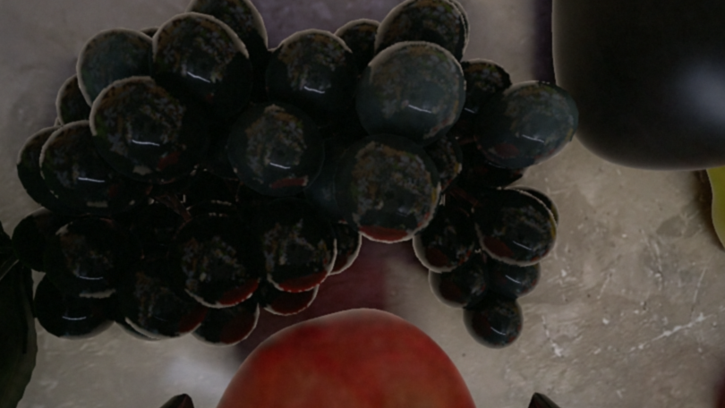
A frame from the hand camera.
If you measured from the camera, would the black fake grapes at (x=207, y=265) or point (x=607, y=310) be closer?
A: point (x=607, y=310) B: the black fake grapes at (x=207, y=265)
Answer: B
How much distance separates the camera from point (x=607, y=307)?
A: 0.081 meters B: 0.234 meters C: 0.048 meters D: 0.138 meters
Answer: D
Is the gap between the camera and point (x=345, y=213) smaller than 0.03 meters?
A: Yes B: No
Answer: B
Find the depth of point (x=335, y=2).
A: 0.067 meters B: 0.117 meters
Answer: B
